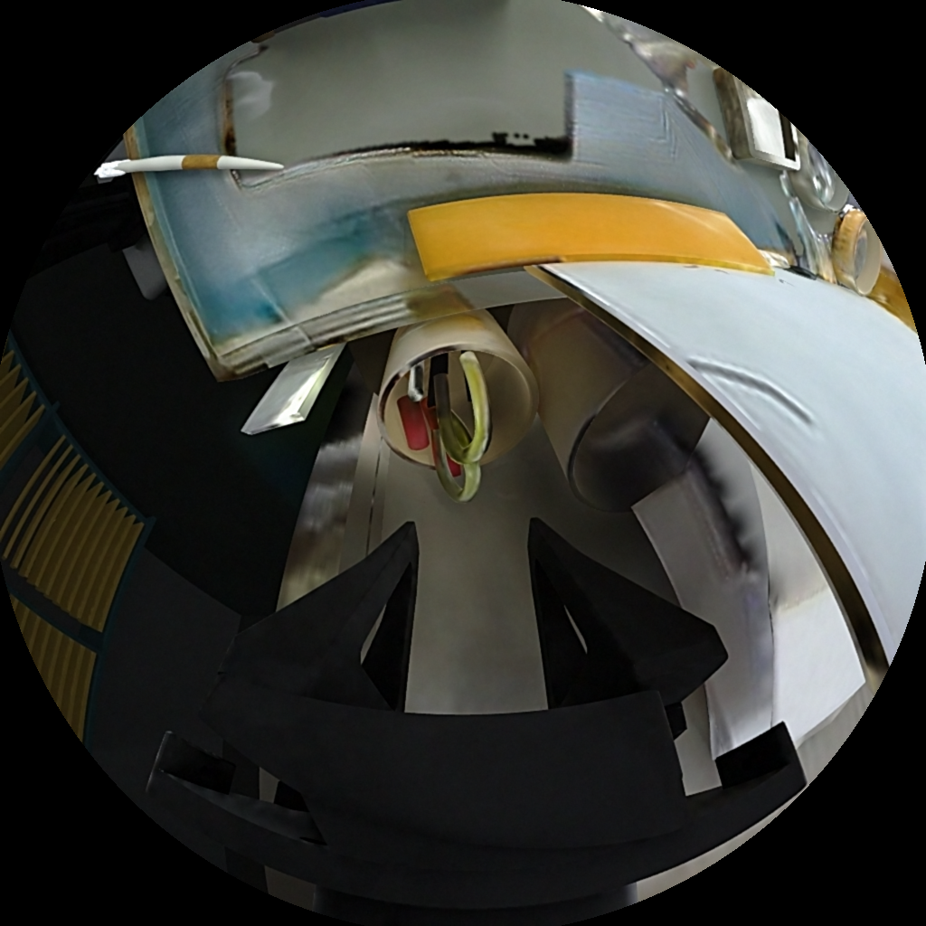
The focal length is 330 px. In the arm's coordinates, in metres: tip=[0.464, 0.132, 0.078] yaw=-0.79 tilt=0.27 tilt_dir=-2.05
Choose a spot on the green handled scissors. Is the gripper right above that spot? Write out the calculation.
Green handled scissors: at (458, 438)
Where the gripper would land: (463, 460)
Error right in the image ≈ -0.001 m
Error up in the image ≈ -0.001 m
Image right, in the arm's axes = (cos(yaw), sin(yaw)) = (cos(-0.79), sin(-0.79)) = (0.704, -0.710)
Image up, in the arm's axes = (-sin(yaw), cos(yaw)) = (0.710, 0.704)
Move = error right × image right + error up × image up = -0.001 × (0.704, -0.710) + (-0.001) × (0.710, 0.704) = (-0.001, 0.000) m
New position = tip + move = (0.464, 0.132) + (-0.001, 0.000) = (0.463, 0.132) m
Distance to move = √((-0.001)² + 0.000²) = 0.001 m
Lined up (within 0.02 m)? 0.001 < 0.02, so yes
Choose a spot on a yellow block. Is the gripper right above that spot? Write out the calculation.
Yellow block: at (460, 225)
Where the gripper would land: (463, 460)
Error right in the image ≈ 0.007 m
Error up in the image ≈ 0.091 m
Image right, in the arm's axes = (cos(yaw), sin(yaw)) = (cos(-0.79), sin(-0.79)) = (0.704, -0.710)
Image up, in the arm's axes = (-sin(yaw), cos(yaw)) = (0.710, 0.704)
Move = error right × image right + error up × image up = 0.007 × (0.704, -0.710) + 0.091 × (0.710, 0.704) = (0.070, 0.059) m
New position = tip + move = (0.464, 0.132) + (0.070, 0.059) = (0.534, 0.191) m
Distance to move = √(0.070² + 0.059²) = 0.092 m
Lined up (within 0.02 m)? 0.092 ≥ 0.02, so no
